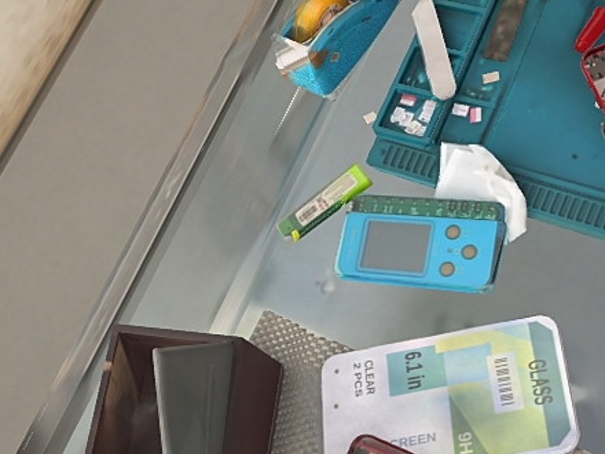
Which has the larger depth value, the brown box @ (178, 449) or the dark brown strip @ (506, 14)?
The dark brown strip.
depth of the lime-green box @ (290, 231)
78.7 centimetres.
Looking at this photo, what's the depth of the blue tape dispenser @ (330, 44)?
79.6 centimetres.
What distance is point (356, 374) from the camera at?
72.4 centimetres.
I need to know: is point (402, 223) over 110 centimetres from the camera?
No.
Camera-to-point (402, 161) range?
78.6 centimetres.
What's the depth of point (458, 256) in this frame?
73.1 centimetres.
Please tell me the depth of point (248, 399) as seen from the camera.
70.3 centimetres.
